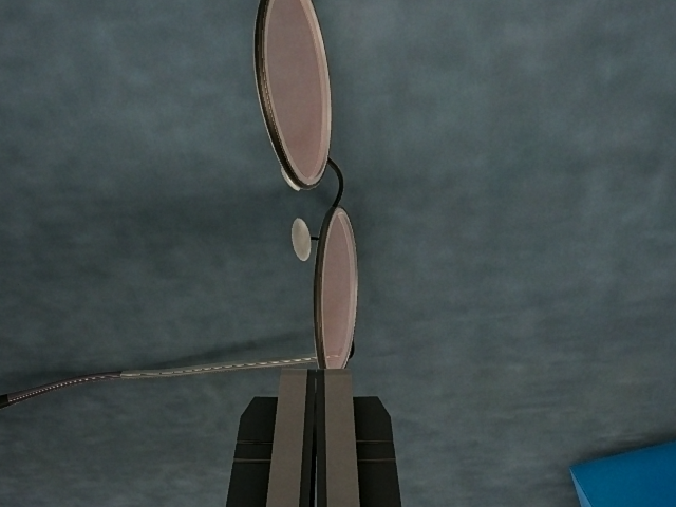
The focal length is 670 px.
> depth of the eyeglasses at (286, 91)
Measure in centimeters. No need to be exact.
15 centimeters
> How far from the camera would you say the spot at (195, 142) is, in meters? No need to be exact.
0.20 meters
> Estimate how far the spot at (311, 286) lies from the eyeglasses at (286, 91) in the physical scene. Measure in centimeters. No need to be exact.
10 centimeters
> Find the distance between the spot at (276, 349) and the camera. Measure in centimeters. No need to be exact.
25 centimeters
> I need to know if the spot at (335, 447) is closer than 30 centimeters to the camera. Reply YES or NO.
YES
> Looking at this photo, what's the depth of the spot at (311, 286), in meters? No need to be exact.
0.24 meters
